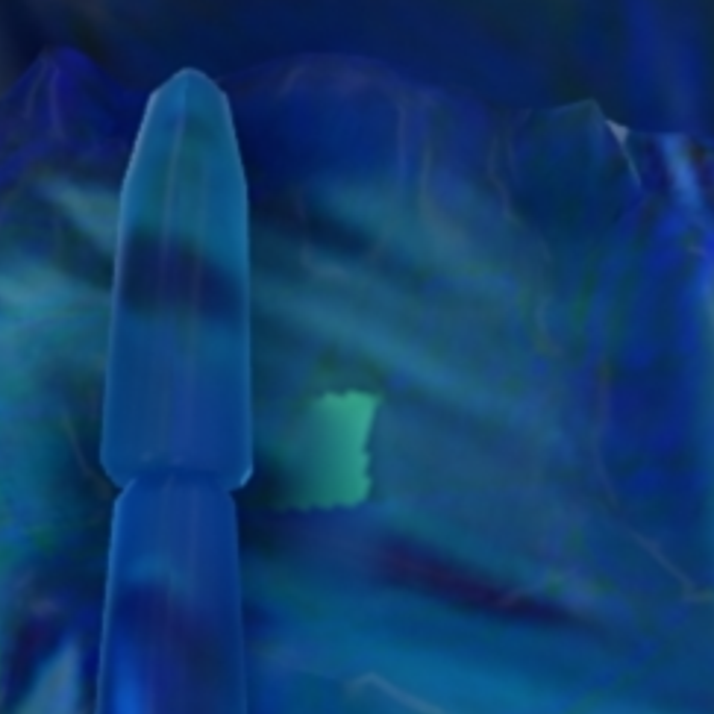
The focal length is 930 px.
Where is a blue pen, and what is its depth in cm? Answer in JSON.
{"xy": [157, 368], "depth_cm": 8.6}
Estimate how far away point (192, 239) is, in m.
0.090
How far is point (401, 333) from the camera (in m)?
0.106
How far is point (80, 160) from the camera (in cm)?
11.8
